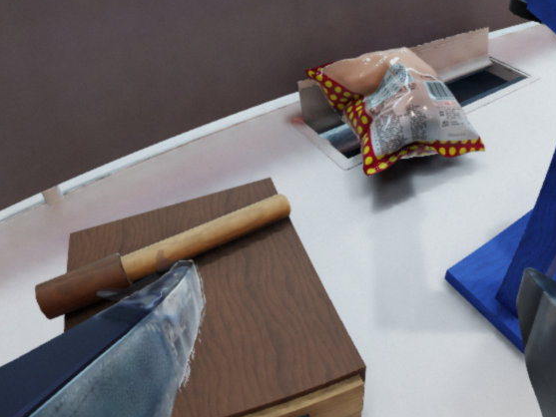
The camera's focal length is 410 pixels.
Prompt: Say which is more distant from the camera: the spot at (443, 102) or the spot at (256, 149).
Response: the spot at (256, 149)

Prompt: I'm wondering how far the spot at (256, 149) is from the spot at (543, 34). In inches, please. No need to be exact.
Response: 27 inches

Prompt: How far into the scene is the spot at (535, 97), counting from the camera? In inches, please. No need to be exact.
Response: 19 inches

Prompt: What is the depth value of the spot at (543, 34)? In inches, please. No need to be exact.
Response: 26 inches

Prompt: Of the two, the spot at (136, 87) and the spot at (190, 138), which one is farther back?
Response: the spot at (190, 138)

Prompt: How far from the camera would you say the spot at (113, 10) is? In inches, please. No need to be exact.
Response: 13 inches

Prompt: Estimate, in the real 3D scene, the distance from the spot at (113, 10) to the spot at (443, 102). In inches, please. No need to be exact.
Response: 13 inches

